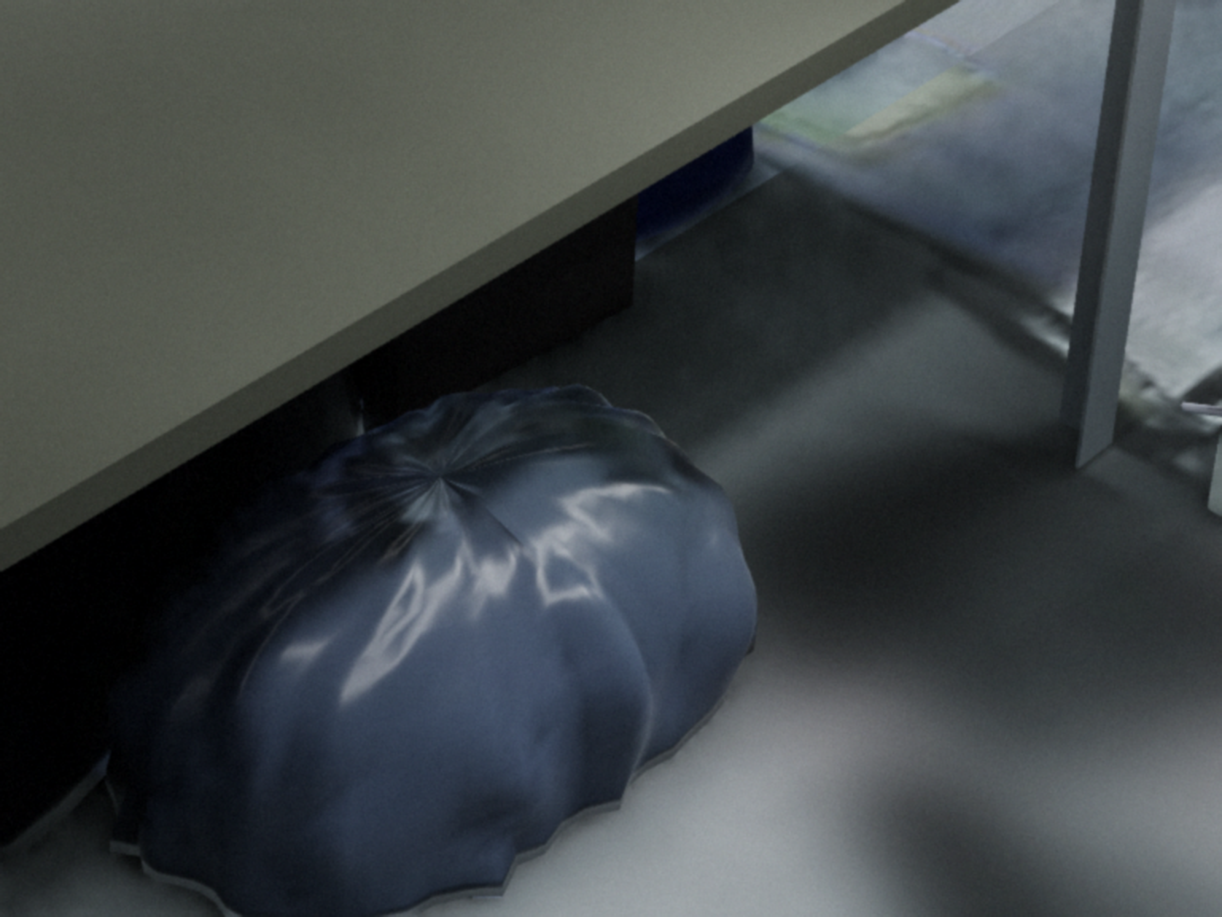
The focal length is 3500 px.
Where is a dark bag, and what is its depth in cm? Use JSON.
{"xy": [459, 706], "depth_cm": 173.7}
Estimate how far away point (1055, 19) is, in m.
2.584
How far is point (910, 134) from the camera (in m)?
2.436
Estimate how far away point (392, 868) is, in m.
1.744
